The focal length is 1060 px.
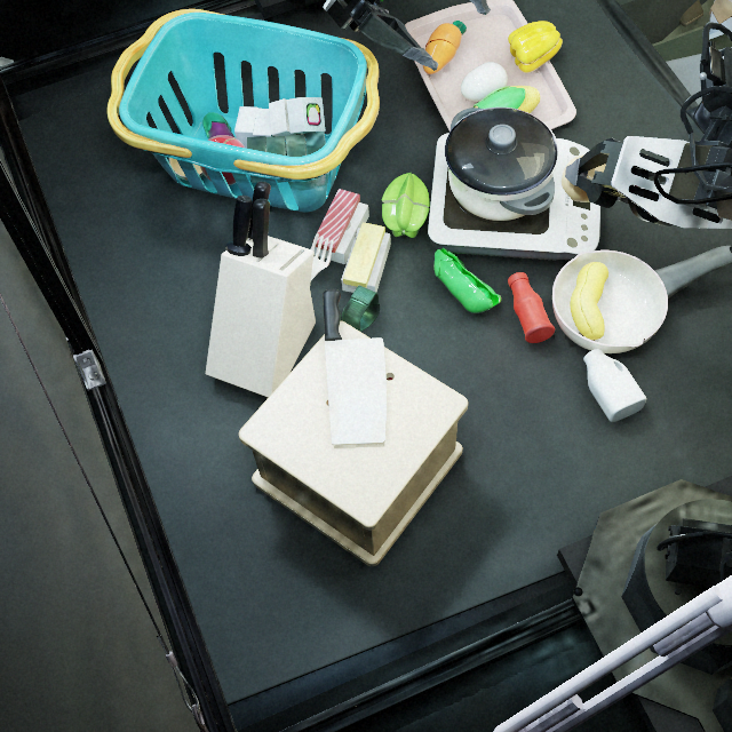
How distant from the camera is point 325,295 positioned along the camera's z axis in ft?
3.258

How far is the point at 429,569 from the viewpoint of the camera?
991 mm

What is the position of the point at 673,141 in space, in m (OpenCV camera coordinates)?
(0.247, -0.181, 0.856)

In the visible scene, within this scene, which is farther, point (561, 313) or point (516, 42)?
point (516, 42)

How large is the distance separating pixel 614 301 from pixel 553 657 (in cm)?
38.2

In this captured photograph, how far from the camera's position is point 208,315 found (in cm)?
113.7

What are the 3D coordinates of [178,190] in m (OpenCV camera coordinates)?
(-0.214, -0.201, 1.221)

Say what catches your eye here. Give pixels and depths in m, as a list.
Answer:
- wooden box (361, 493): 0.912 m
- teal basket (209, 32): 1.182 m
- yellow toy bell pepper (540, 34): 1.245 m
- pot (539, 204): 1.103 m
- white cleaver (360, 405): 0.947 m

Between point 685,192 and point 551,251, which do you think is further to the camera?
point 551,251

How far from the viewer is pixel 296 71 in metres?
1.303

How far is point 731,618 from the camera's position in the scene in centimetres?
18.8

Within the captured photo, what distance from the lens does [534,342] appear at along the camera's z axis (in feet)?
3.606

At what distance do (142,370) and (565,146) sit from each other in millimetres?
524

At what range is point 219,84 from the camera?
4.259ft

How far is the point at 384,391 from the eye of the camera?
3.124 feet

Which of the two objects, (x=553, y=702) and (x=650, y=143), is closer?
(x=553, y=702)

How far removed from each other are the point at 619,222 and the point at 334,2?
39.6 cm

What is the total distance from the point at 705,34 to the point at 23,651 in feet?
2.284
